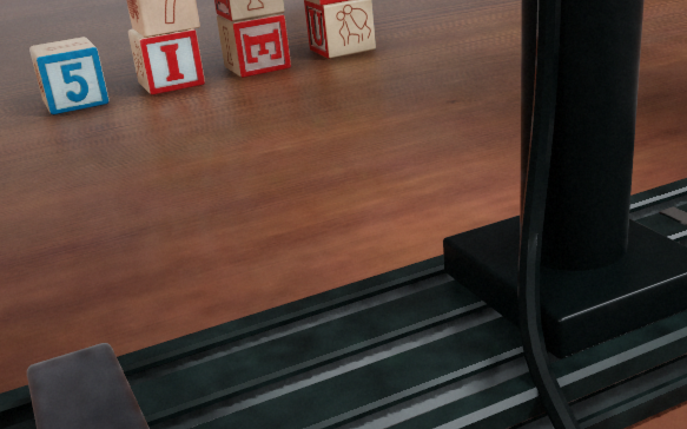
farther item, point (443,363) vs point (407,269):
Point (407,269).
point (104,126) z-depth:
40.9 cm.
foreground pick, point (454,209) vs point (616,160):
Point (616,160).
